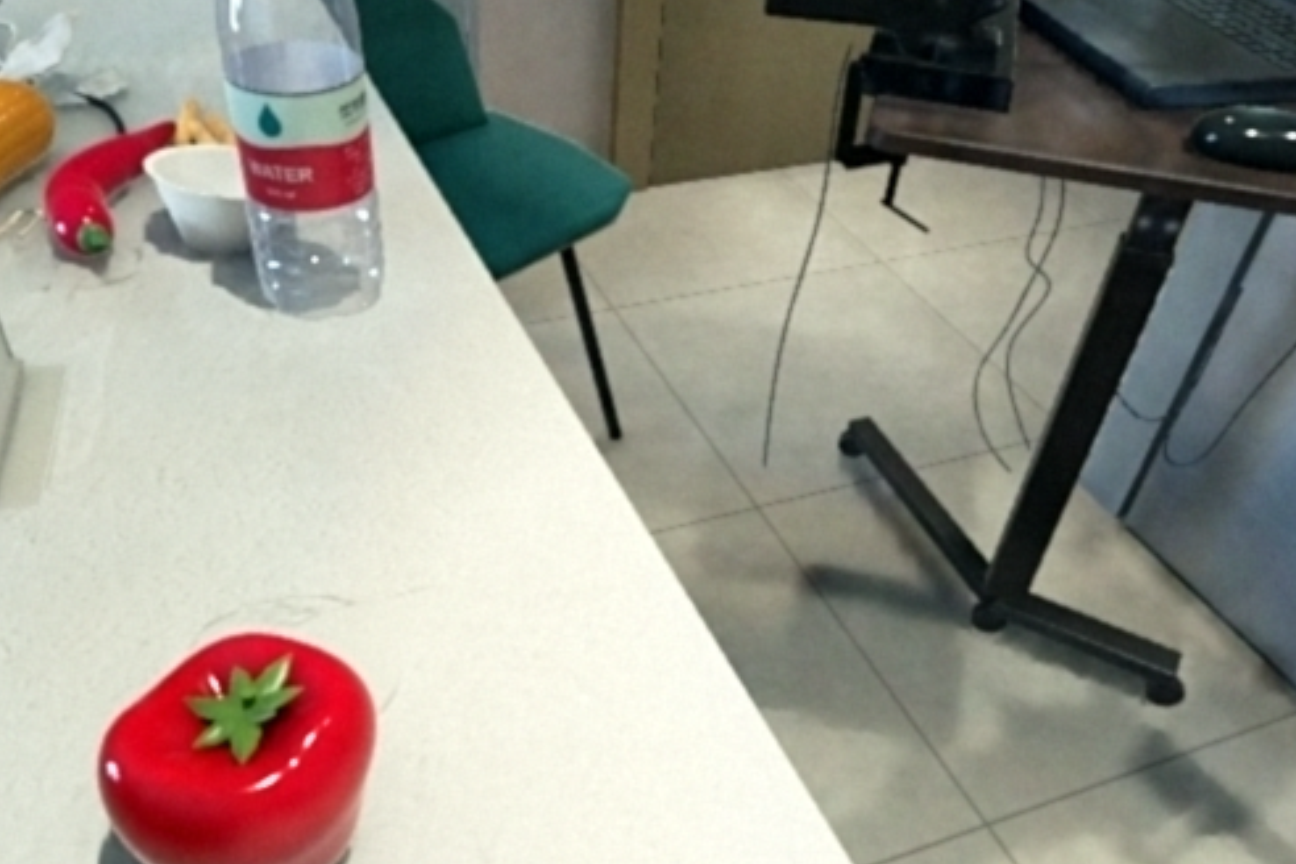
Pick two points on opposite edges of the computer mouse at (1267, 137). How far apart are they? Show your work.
Real span ≈ 4.9 cm
Opposite edges: (1262, 170), (1272, 108)
Span in the image = √((1272 − 1262)² + (170 − 108)²) = 63 px
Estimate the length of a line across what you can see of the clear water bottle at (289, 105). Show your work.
Real span ≈ 6.0 cm
Opposite edges: (232, 114), (365, 95)
Span in the image = √((365 − 232)² + (114 − 95)²) = 134 px
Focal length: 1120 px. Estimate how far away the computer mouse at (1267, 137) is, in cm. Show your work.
Distance = focal length × real span / span in the image = 1120 × 4.9 / 63 = 87.1 cm
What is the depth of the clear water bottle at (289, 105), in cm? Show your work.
Distance = focal length × real span / span in the image = 1120 × 6.0 / 134 = 50.1 cm
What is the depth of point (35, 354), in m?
0.537
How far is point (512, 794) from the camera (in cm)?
36.9
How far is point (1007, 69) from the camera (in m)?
0.926
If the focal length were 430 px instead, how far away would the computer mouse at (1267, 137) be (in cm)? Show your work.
Distance = focal length × real span / span in the image = 430 × 4.9 / 63 = 33.4 cm
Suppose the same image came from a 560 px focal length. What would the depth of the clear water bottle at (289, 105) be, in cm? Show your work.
Distance = focal length × real span / span in the image = 560 × 6.0 / 134 = 25.1 cm
